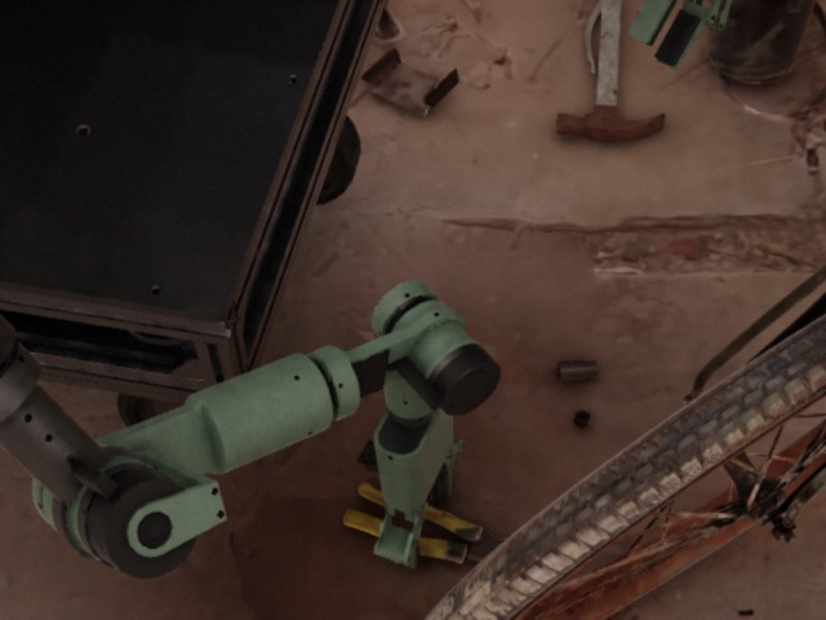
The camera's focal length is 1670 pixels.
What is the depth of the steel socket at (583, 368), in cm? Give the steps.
Real size ≈ 3.9 cm
Edge pixels: (559, 370), (597, 367)
Size in pixels = √((597 - 559)² + (370 - 367)²) = 38 px
Distance = focal length × real size / size in pixels = 1670 × 3.9 / 38 = 171.4 cm
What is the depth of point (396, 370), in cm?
129.4
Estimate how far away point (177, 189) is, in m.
1.390
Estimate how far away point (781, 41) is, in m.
1.908
